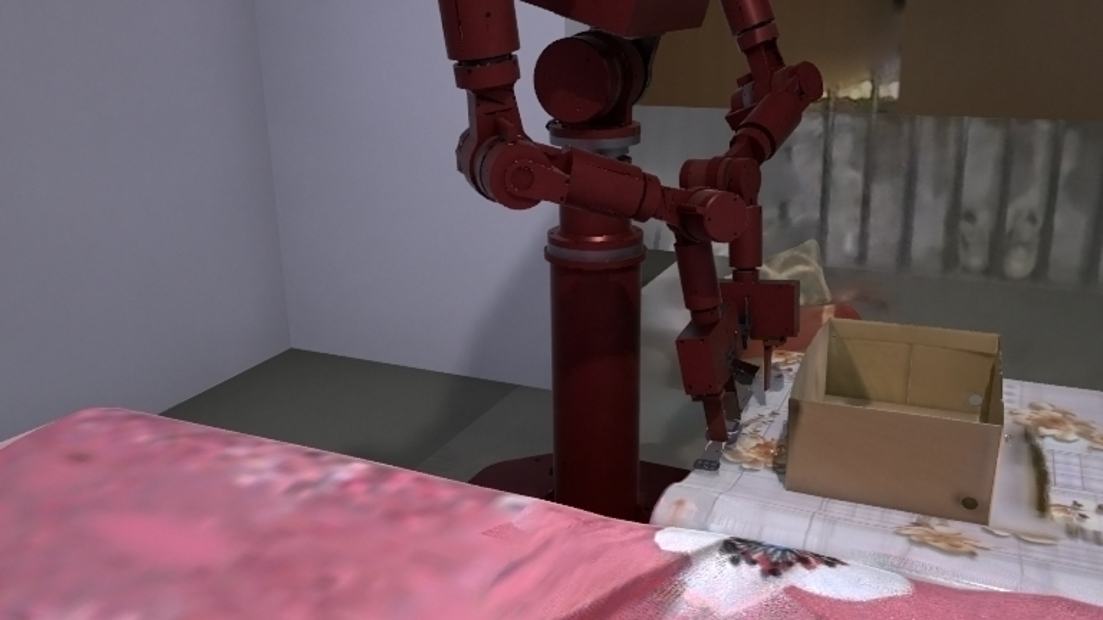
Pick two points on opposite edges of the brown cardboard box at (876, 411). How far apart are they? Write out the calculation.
Actual size ≈ 22.6 cm
Opposite edges: (788, 398), (1003, 431)
Size in pixels = √((1003 − 788)² + (431 − 398)²) = 218 px
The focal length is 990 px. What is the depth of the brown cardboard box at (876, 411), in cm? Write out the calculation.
Depth = focal length × actual size ÷ size in pixels = 990 × 22.6 ÷ 218 = 102.6 cm
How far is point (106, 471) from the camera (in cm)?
116.9
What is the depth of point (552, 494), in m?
1.541
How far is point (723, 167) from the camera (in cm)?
135.0
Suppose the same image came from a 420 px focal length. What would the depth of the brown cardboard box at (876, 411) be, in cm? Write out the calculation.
Depth = focal length × actual size ÷ size in pixels = 420 × 22.6 ÷ 218 = 43.5 cm
